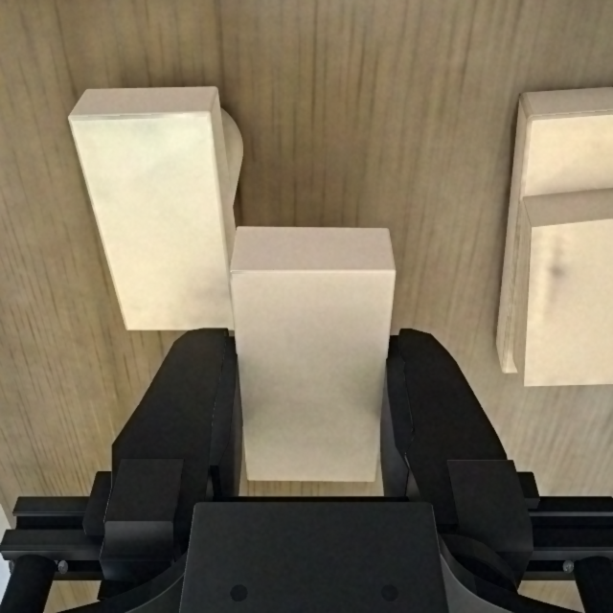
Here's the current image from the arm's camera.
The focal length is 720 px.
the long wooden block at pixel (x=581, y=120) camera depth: 0.18 m
